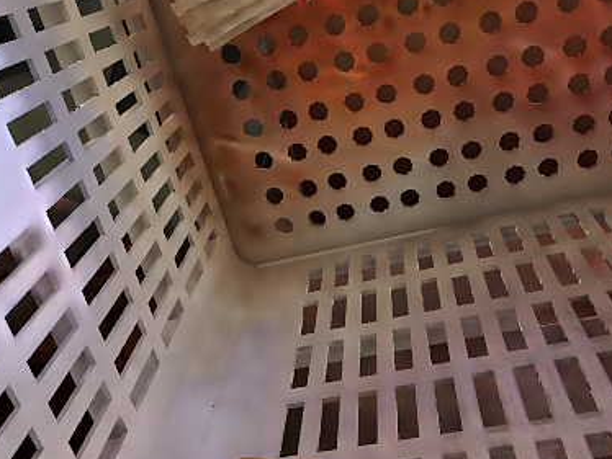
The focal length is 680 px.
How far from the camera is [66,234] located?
9.80 inches

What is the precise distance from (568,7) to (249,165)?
0.199 m

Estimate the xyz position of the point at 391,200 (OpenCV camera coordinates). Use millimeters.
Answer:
(53, -18, 429)

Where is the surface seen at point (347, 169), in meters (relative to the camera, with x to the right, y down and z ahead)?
(0.025, -0.037, 0.424)

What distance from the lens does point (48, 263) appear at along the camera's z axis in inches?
9.17

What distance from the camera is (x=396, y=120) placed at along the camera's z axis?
0.418 meters

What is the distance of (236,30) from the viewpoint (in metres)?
0.342

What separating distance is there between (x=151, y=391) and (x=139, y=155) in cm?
11.6

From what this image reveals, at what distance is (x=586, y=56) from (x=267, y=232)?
21.0 centimetres

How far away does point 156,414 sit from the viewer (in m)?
0.287

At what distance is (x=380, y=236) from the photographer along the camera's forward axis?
0.439 meters

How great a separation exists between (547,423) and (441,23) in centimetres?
23.0

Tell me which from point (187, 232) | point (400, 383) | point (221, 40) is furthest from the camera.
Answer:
point (187, 232)

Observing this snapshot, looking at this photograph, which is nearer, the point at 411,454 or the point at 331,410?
the point at 411,454

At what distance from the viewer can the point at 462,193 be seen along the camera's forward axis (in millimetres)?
424

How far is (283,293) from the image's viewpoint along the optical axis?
407mm

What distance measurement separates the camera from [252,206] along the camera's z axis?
0.438m

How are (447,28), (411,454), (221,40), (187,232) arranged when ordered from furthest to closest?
(447,28) → (187,232) → (221,40) → (411,454)

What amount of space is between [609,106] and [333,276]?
18.2cm

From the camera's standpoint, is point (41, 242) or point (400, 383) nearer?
point (41, 242)

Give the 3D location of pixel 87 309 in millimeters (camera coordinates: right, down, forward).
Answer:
(-82, 30, 251)

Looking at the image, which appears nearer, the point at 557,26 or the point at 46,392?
the point at 46,392

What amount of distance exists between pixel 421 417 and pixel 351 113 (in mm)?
200
